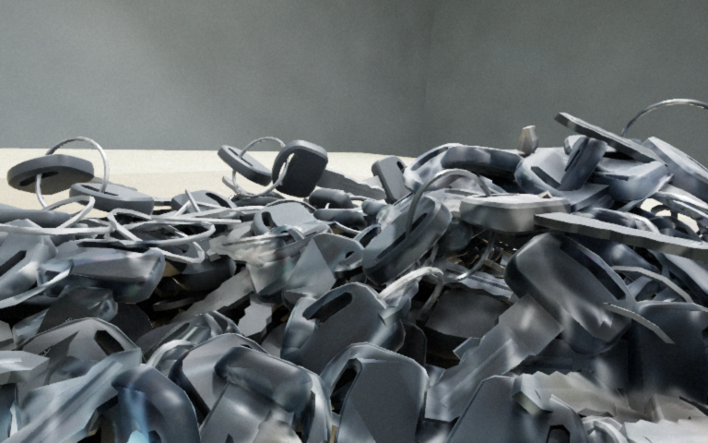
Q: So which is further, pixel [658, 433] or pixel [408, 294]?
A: pixel [408, 294]
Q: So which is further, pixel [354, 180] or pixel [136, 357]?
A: pixel [354, 180]
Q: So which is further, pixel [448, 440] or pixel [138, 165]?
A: pixel [138, 165]
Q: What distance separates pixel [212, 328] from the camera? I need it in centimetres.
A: 9.0 cm
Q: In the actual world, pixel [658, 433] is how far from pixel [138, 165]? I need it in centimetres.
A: 68.6 cm
